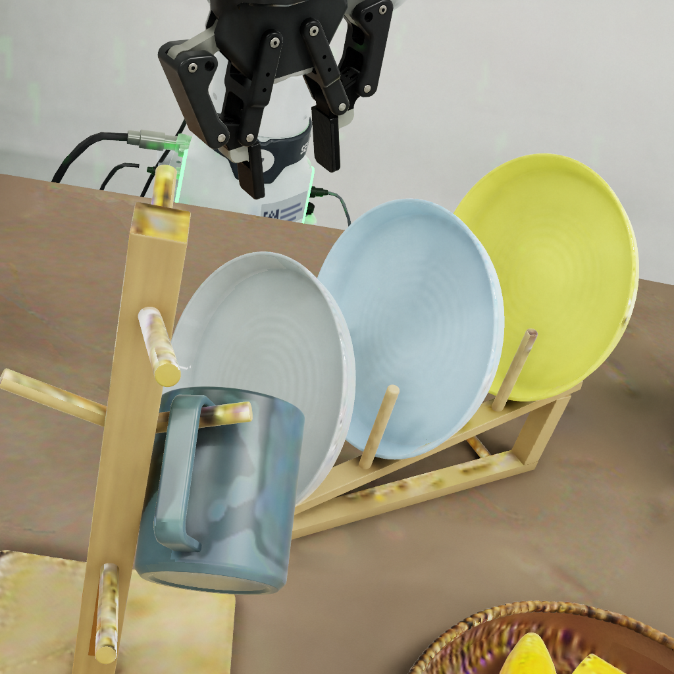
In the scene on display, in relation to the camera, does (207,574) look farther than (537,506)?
No

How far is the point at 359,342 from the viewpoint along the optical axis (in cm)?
87.1

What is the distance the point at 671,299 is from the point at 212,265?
48.6 cm

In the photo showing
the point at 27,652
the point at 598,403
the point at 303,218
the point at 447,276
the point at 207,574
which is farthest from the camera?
the point at 303,218

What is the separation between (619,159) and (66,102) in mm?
878

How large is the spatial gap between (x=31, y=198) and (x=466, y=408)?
49.1 cm

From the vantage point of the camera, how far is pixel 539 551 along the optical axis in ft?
2.899

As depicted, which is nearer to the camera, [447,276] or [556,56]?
[447,276]

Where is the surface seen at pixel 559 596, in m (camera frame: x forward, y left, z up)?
(0.853, -0.163, -0.191)

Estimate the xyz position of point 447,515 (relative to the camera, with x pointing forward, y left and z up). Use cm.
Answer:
(88.8, -8.5, -13.7)

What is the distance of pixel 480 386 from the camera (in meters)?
0.760

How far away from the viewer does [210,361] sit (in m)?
0.838

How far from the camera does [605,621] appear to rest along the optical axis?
2.620 ft

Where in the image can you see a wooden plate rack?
(341,509)

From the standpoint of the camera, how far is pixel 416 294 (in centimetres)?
83.0

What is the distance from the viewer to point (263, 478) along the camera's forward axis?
585 millimetres

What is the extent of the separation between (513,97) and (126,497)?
4.397 ft

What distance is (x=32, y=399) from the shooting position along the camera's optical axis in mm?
552
